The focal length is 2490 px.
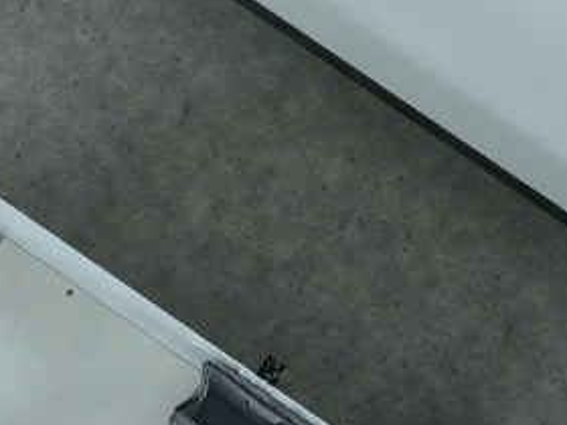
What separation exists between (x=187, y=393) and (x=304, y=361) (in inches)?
33.91

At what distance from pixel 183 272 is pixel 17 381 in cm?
92.9

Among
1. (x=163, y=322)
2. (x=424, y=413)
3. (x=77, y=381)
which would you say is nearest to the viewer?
(x=163, y=322)

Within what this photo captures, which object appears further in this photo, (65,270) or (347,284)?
(347,284)

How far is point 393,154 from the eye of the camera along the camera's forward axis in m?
5.765

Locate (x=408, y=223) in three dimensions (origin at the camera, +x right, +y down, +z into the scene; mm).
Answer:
(287, 26, 5738)

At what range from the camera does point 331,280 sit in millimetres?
5706

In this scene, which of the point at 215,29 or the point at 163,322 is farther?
the point at 215,29

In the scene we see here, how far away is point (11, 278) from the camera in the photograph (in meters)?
4.863

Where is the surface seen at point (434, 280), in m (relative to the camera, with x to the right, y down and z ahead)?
(0.347, 0.156, 5.719)

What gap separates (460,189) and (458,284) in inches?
8.77

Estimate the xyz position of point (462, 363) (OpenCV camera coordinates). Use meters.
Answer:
(0.410, 0.345, 5.689)

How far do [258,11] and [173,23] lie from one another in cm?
20.3

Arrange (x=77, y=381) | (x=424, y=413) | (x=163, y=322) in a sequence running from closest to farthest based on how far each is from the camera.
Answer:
(x=163, y=322) < (x=77, y=381) < (x=424, y=413)

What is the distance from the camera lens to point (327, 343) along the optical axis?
5680mm

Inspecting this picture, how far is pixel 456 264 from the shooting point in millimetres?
5728

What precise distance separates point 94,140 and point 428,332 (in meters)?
0.887

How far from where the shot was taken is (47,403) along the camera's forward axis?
482.5cm

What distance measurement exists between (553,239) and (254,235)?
0.693 metres

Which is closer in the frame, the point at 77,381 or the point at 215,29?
the point at 77,381

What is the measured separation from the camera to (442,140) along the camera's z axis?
576.7cm

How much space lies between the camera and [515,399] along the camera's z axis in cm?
568.0

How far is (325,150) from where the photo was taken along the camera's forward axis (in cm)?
575.8
